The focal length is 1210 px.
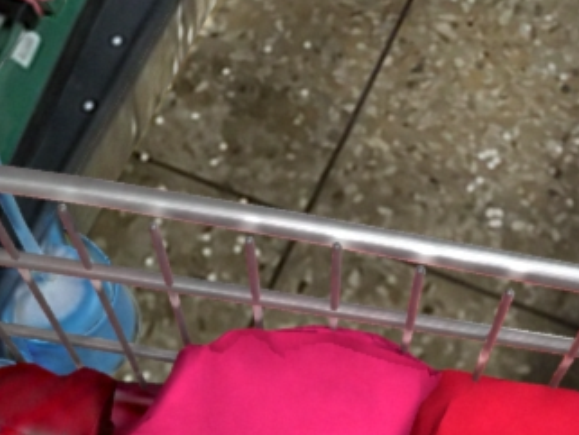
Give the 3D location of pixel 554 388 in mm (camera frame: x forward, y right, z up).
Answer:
(378, 84, -54)

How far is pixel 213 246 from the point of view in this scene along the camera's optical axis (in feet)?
3.781

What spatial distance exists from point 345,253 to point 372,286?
0.137ft

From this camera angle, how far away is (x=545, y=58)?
1241 millimetres

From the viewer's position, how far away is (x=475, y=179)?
1.181m

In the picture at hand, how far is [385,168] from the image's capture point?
1.187 m

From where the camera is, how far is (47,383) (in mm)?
437

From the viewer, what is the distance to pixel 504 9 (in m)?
1.268

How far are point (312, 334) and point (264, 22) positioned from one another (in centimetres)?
92.5

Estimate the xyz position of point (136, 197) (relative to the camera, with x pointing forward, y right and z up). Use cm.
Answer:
(32.3, -4.0, 0.5)

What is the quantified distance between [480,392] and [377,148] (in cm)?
82.8

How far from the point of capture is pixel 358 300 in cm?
112.5

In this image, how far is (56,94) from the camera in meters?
1.065

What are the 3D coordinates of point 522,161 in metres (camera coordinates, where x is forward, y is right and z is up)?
(1.189, 0.229, 0.055)

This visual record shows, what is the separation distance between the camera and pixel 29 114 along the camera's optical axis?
3.362 feet
